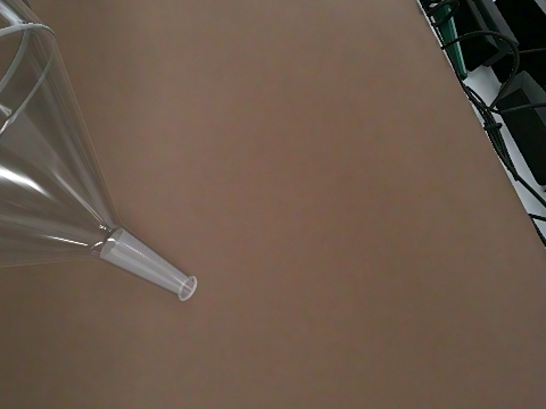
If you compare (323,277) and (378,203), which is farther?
(378,203)

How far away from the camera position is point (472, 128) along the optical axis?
0.411 m

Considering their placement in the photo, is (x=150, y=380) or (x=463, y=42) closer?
(x=150, y=380)

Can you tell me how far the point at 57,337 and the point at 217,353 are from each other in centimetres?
6.8

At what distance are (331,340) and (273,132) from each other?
14.4 cm

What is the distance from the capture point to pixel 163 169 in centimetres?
15.3

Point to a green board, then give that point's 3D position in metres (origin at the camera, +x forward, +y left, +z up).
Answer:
[456, 60], at (0.486, -0.286, 0.228)

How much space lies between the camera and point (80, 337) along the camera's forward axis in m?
0.105

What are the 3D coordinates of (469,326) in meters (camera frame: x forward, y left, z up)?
(0.234, -0.146, -0.093)

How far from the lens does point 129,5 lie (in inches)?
7.50

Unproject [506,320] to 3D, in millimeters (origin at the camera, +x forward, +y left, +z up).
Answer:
(263, -193, -98)

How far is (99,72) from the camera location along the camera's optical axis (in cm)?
15.7

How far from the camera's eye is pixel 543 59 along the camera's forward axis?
541mm

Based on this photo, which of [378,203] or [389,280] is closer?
[389,280]

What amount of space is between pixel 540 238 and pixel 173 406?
432 mm

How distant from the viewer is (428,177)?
0.299 m

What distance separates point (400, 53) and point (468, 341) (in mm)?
351

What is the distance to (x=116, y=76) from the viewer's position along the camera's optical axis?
6.37 inches
